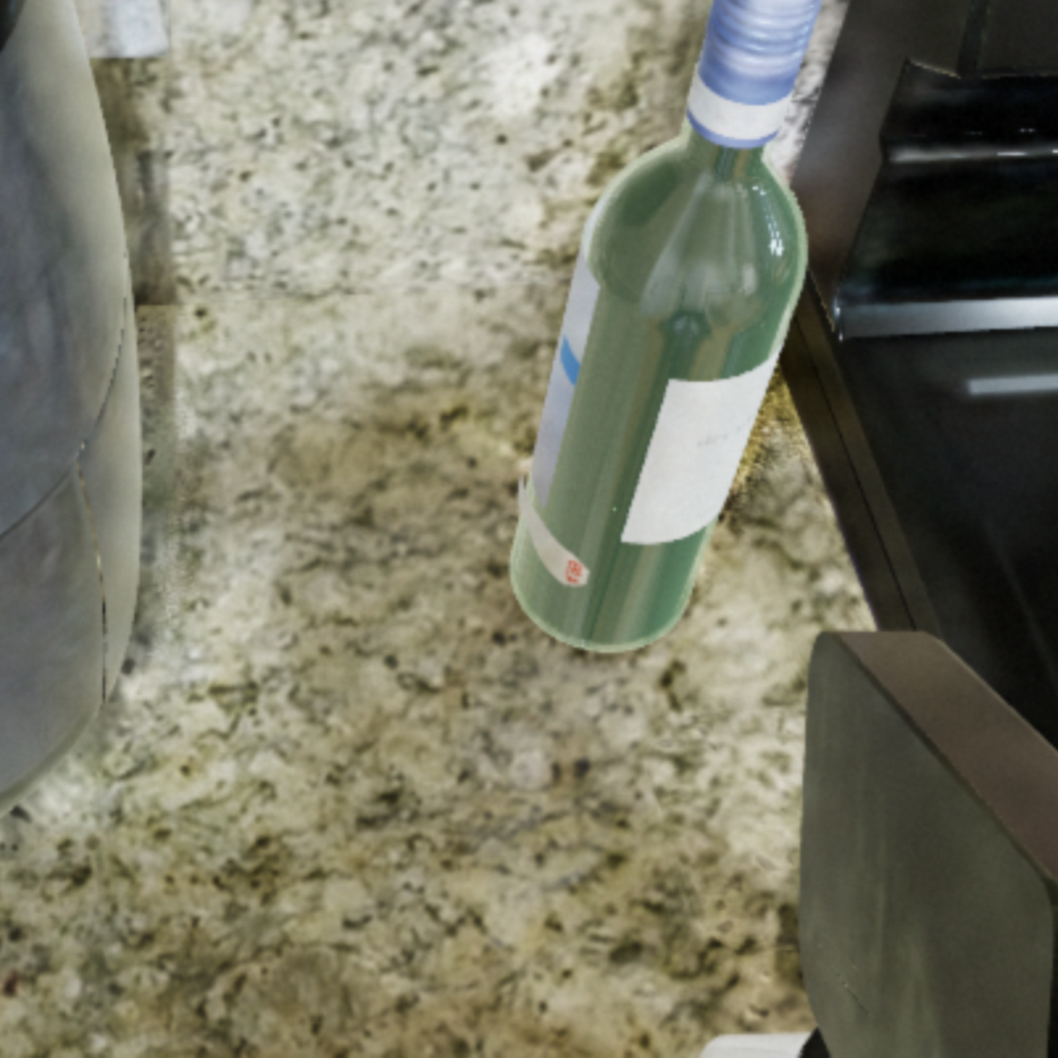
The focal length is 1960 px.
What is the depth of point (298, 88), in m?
0.800
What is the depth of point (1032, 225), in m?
0.795
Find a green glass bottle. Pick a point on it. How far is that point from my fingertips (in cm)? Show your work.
Where the fingertips would meet: pixel (263, 775), depth ≈ 11.6 cm
Green glass bottle: pixel (711, 303), depth ≈ 61.9 cm
Forward = object depth - fingertip depth = 61.9 - 11.6 = 50.3 cm
Right of the fingertips ≈ 13.6 cm
Down from the fingertips ≈ -5.9 cm
Distance = √(forward² + right² + down²) = √(50.3² + 13.6² + (-5.9)²) = 52.4 cm
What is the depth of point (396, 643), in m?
0.775
